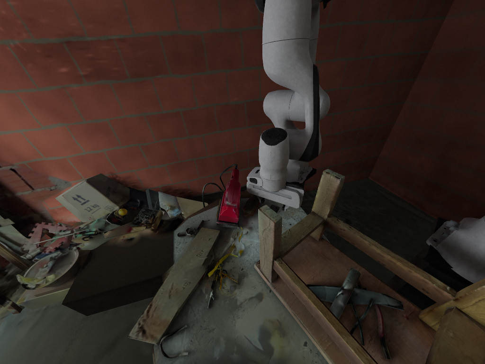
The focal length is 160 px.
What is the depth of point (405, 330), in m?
0.344
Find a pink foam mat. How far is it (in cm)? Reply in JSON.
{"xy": [38, 231], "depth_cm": 131.3}
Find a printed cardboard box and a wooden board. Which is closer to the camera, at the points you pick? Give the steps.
Printed cardboard box: pixel (99, 203), depth ≈ 121.5 cm
Wooden board: pixel (169, 292), depth ≈ 43.6 cm
Comparison: 43.6 < 121.5
Closer to the camera: wooden board
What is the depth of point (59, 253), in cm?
123.0
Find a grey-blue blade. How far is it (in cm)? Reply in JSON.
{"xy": [389, 301], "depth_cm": 36.5}
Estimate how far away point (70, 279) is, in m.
1.151
